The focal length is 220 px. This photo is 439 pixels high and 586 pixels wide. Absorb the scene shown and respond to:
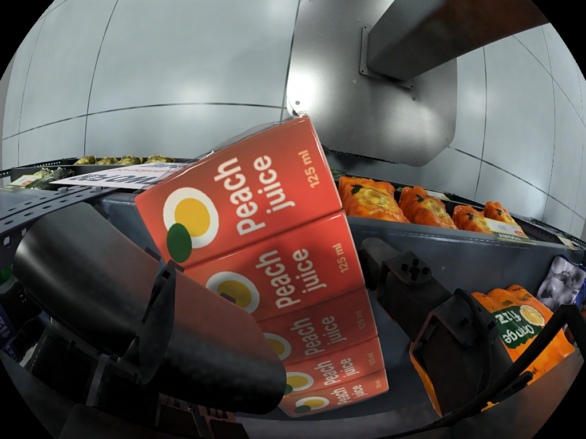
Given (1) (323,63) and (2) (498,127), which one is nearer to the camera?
(1) (323,63)

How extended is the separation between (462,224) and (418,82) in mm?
459

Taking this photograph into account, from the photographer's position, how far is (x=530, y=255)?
0.687ft

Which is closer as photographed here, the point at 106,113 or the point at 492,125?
the point at 106,113

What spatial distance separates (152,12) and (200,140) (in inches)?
36.09

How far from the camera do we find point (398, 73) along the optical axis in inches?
18.67

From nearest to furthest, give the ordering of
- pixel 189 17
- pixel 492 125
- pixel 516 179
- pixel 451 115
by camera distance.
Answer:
pixel 451 115
pixel 189 17
pixel 492 125
pixel 516 179

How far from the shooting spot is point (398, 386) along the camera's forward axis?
27.0 centimetres

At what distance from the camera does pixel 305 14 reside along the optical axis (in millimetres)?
457

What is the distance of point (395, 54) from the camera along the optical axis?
37.3cm

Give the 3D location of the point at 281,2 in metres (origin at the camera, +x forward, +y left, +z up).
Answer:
(0.738, 0.056, 1.082)

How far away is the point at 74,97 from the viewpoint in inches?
30.85

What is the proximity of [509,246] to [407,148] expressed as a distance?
461mm

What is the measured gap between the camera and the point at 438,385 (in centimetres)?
6.8

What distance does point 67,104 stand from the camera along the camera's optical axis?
789mm

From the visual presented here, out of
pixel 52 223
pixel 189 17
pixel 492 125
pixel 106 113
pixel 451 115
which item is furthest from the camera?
pixel 492 125

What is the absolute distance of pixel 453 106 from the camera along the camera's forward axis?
0.542 m

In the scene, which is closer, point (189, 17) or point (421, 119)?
point (421, 119)

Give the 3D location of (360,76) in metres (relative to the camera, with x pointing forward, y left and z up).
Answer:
(0.522, -0.191, 0.403)

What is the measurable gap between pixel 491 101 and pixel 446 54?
119.2cm

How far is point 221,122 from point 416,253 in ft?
3.220

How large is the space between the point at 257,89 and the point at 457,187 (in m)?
1.192

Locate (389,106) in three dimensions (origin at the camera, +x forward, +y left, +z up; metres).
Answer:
(0.548, -0.281, 0.327)
